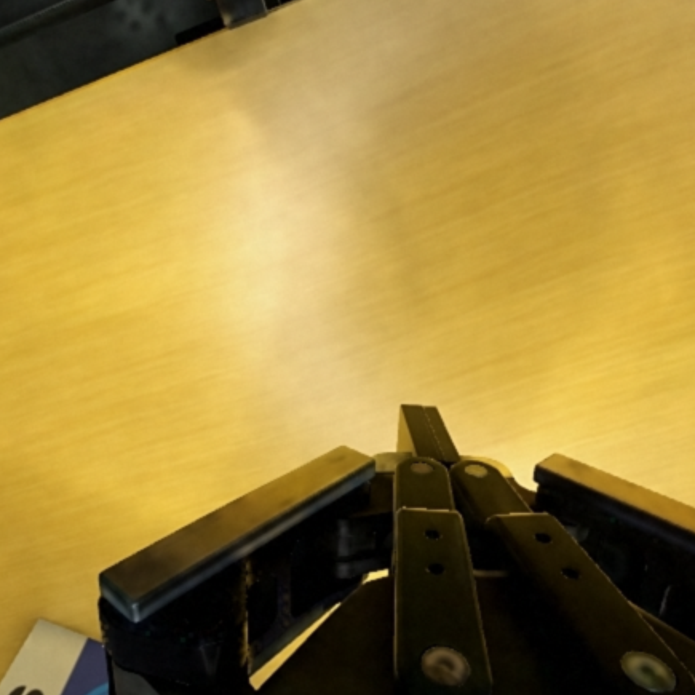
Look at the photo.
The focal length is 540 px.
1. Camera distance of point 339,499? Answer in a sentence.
It's 4.3 inches away.
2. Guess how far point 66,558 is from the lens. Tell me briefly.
Around 11.6 inches.
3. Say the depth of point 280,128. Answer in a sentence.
It's 8.6 inches away.
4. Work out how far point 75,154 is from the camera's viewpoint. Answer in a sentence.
That's 8.7 inches.
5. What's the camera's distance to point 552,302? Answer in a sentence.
Its depth is about 9.7 inches.
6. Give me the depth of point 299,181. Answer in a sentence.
Point 299,181 sits about 8.9 inches away.
